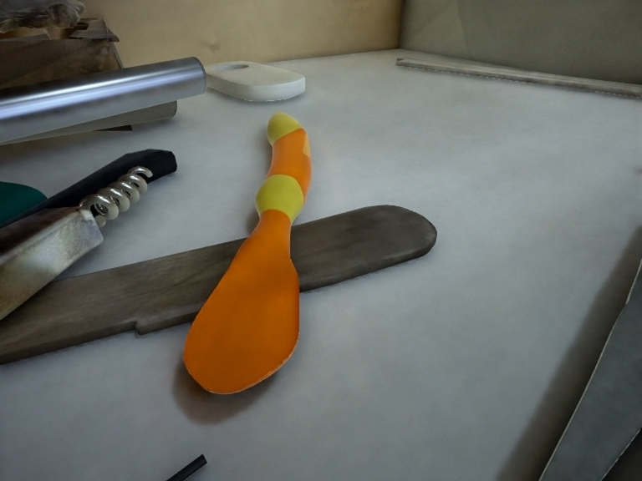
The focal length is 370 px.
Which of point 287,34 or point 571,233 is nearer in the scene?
point 571,233

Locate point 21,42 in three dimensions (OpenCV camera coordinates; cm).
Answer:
(-14.3, -9.5, 17.5)

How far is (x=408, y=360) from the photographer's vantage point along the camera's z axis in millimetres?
73

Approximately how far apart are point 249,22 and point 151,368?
36.7 cm

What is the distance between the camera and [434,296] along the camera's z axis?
0.088 m

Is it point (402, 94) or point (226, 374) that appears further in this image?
point (402, 94)

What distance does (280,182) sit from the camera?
0.363 feet

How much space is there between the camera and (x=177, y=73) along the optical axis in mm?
178

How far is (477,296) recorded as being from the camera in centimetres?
8.8

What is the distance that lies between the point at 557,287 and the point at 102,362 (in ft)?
0.340

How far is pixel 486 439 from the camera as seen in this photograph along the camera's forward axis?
60mm

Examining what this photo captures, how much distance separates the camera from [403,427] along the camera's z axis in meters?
0.062

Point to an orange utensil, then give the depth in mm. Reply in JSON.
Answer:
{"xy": [264, 331], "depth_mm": 70}

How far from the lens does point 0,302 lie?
76mm

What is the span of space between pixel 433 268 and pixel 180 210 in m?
0.084

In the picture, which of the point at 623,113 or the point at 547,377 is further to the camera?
the point at 623,113

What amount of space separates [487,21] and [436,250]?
1.097ft

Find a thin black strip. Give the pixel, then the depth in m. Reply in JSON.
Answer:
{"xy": [186, 472], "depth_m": 0.055}

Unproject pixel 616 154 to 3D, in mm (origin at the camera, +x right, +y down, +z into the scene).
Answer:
(127, -37, 158)
